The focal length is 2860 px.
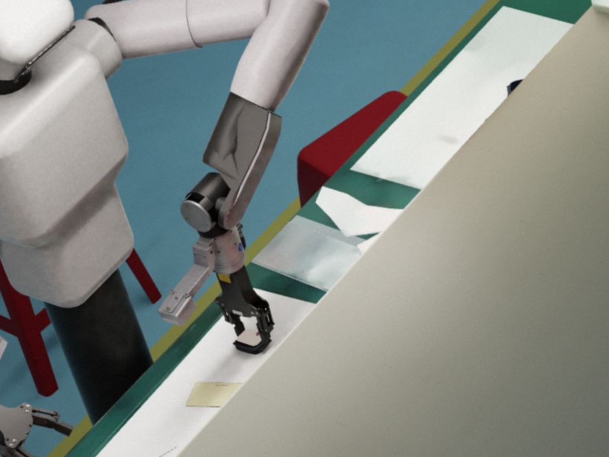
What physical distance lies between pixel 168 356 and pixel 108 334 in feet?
0.362

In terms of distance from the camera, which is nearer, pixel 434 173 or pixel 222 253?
pixel 222 253

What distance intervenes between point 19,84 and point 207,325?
1.910 feet

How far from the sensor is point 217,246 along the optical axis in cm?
435.1

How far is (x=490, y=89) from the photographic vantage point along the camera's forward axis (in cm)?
487.9

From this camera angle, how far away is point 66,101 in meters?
4.230

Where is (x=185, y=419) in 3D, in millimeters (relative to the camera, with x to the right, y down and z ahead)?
(-185, 296, 4415)

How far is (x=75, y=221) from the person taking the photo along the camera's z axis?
14.195 feet

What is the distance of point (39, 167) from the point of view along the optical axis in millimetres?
4214

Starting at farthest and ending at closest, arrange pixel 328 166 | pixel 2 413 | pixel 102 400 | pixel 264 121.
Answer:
1. pixel 328 166
2. pixel 102 400
3. pixel 264 121
4. pixel 2 413

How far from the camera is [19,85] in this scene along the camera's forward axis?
4.215 meters

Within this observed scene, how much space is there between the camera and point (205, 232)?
4.337 m

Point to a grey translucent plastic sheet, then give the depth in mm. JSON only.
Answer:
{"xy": [303, 251], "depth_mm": 4661}

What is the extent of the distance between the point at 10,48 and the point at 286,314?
72.5cm

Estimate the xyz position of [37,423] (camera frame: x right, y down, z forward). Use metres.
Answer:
(-0.372, 0.272, 3.987)

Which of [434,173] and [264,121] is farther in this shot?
[434,173]

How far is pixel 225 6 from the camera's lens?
4310 mm

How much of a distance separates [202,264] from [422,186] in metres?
0.526
